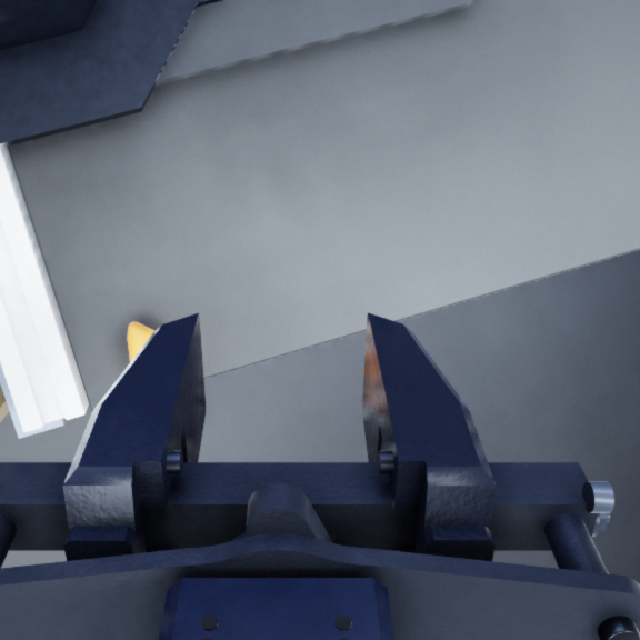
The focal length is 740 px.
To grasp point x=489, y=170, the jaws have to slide right.
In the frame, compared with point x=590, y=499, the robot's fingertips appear higher.
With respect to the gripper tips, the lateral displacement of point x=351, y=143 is 22mm right.
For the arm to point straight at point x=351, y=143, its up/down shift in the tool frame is 19mm up.
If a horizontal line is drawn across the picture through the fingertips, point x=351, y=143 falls above it.
